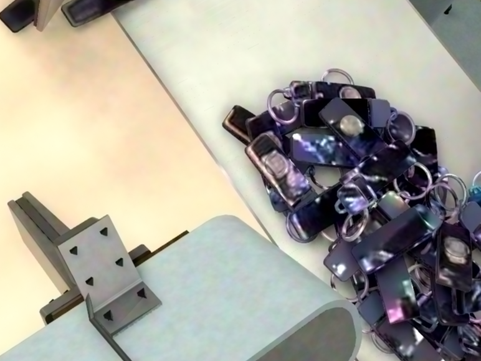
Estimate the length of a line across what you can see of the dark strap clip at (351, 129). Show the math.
Physical size ≈ 2.0 cm
Endpoints: (340, 141), (362, 119)
Size in pixels = √((362 - 340)² + (141 - 119)²) = 31 px
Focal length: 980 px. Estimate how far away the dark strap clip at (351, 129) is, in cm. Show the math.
Depth = focal length · physical size / size in pixels = 980 · 2.0 / 31 = 63.2 cm
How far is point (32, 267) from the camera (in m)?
0.587
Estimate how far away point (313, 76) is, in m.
0.677
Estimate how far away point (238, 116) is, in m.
0.648
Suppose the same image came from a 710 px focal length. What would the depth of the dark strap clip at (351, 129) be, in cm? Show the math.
Depth = focal length · physical size / size in pixels = 710 · 2.0 / 31 = 45.8 cm
